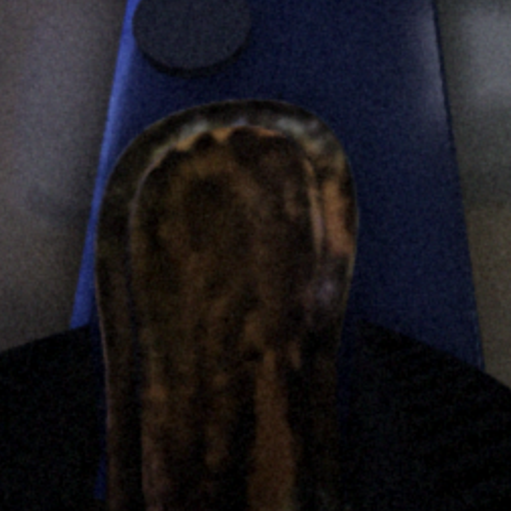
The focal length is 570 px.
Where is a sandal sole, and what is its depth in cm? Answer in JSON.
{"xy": [260, 479], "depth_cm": 7.9}
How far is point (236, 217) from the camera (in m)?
0.096
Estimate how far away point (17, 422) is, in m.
0.060
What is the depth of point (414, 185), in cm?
11.9
